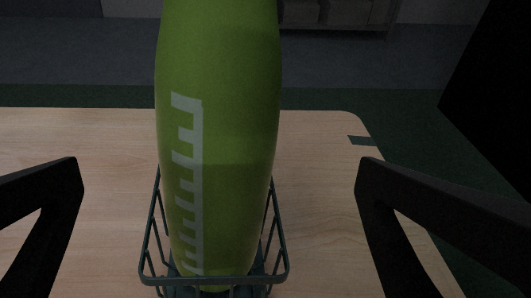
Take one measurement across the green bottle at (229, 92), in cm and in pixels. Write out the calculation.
Physical size ≈ 6.1 cm
Endpoints: (155, 92), (281, 92)
Size in pixels = 281 − 155 = 126 px
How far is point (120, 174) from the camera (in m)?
0.407
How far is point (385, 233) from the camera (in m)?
0.092
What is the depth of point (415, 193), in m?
0.076
